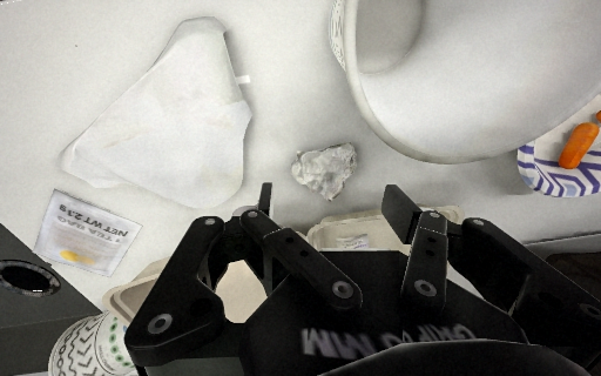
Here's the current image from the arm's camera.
Who's closer to the camera, the white sachet packet at pixel (68, 232) or the baby carrot at pixel (583, 140)?
Answer: baby carrot
What's the depth of the crumpled tissue at pixel (326, 180) in this frame in inches? Number only.
Answer: 8.0
how much farther is pixel (18, 178) compared to pixel (359, 328)
(Unit: inches) Number only.
Answer: 5.6
Which of pixel (186, 303) and pixel (351, 134) is at the front, depth-wise?
Answer: pixel (186, 303)
distance from camera to pixel (345, 2) in inches? Number only.
Answer: 2.4
Along the viewing direction, how far away is pixel (532, 263) in inches? Number only.
Answer: 3.5
Taking depth into account, what's the distance between pixel (345, 2) and pixel (186, 303) in inches? Number only.
Answer: 3.6
Based on this photo, what's the distance between the baby carrot at pixel (583, 140) and pixel (18, 178) in inches? Number only.
Answer: 18.8
